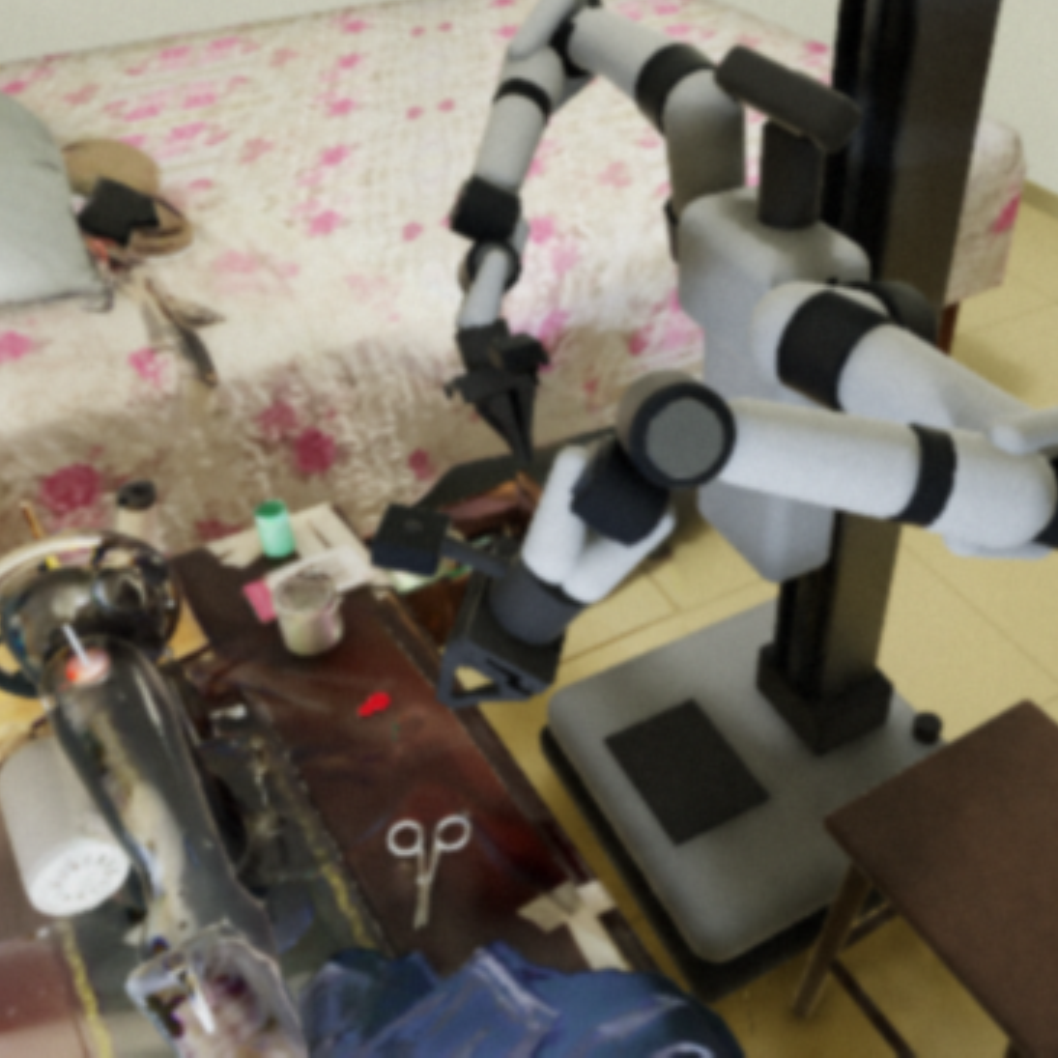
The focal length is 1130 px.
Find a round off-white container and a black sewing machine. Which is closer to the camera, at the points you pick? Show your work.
Round off-white container: at (331, 633), depth ≈ 96.6 cm
Black sewing machine: at (143, 778), depth ≈ 64.0 cm
Depths: 64.0 < 96.6
Closer to the camera: black sewing machine
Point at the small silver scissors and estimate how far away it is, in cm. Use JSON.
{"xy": [427, 879], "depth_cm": 78.2}
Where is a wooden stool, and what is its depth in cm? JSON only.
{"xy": [1044, 900], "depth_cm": 115.2}
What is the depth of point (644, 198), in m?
1.793
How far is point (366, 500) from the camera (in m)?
1.657
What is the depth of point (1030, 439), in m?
0.706
